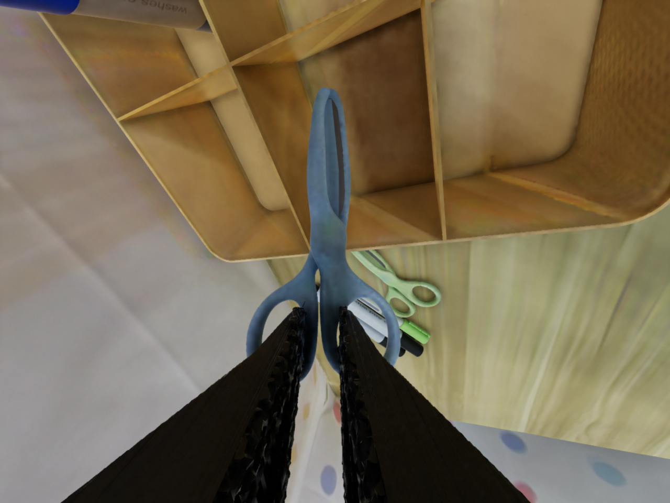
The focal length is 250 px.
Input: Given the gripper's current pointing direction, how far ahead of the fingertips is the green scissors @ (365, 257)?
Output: 14.1 cm
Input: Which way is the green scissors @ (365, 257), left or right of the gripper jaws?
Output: right
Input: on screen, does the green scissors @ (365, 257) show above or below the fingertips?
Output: above
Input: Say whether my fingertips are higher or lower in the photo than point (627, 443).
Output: higher
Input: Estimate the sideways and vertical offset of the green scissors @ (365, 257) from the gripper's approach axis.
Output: right by 3.6 cm / down by 5.2 cm
